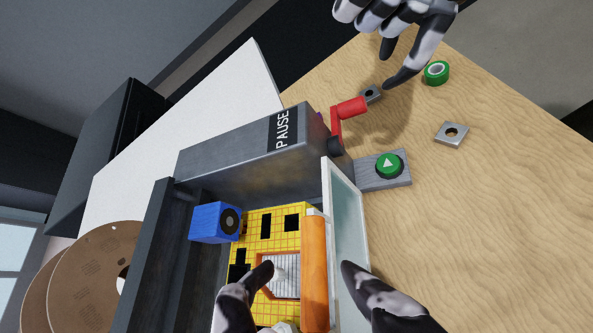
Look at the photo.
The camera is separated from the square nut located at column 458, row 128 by 29cm.
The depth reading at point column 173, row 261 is 27cm.
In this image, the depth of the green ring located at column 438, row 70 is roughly 34cm.
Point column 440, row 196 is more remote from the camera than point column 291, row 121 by 5cm.
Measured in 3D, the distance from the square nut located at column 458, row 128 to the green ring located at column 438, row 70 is 10cm.
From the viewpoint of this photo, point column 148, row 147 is 75cm away.
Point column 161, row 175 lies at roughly 64cm from the camera.
